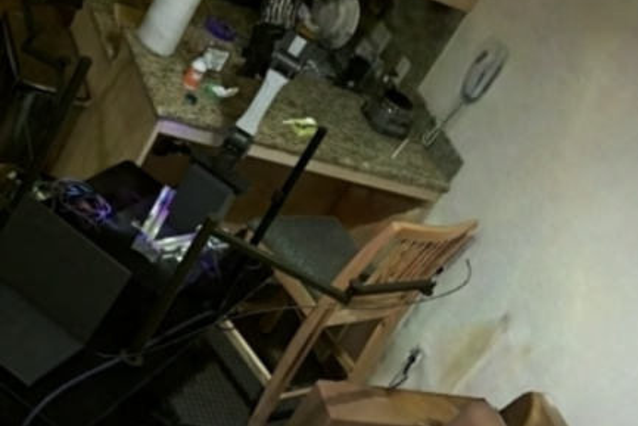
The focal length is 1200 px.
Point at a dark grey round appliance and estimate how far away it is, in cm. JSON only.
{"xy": [394, 120], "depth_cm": 440.2}
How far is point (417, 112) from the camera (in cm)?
460.9
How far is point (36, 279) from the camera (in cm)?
302.1
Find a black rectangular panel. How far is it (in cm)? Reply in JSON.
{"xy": [72, 294], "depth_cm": 300.6}
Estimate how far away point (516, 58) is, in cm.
424.0
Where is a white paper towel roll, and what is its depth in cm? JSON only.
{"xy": [167, 6], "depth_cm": 386.9}
